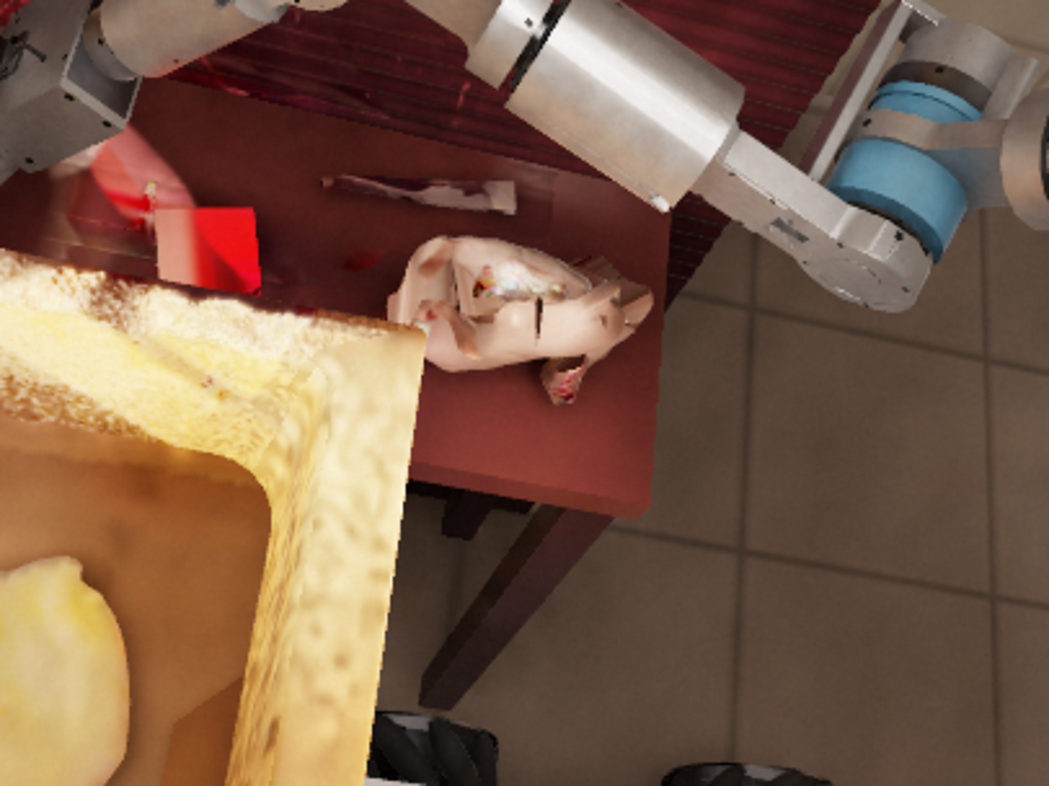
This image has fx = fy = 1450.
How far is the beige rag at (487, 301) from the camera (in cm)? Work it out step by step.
Physical size ~ 14.0 cm
Edges: (406, 275), (619, 343)
Size in the image = sqrt((619 - 406)**2 + (343 - 275)**2) = 224 px
Distance = focal length * physical size / size in the image = 1450 * 14.0 / 224 = 90.6 cm
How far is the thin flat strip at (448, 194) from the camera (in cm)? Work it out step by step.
Physical size ~ 11.2 cm
Edges: (348, 190), (513, 197)
Size in the image = sqrt((513 - 348)**2 + (197 - 190)**2) = 165 px
Distance = focal length * physical size / size in the image = 1450 * 11.2 / 165 = 98.4 cm
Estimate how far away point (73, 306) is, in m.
0.715
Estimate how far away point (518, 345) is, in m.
0.900
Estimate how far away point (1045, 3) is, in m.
1.809
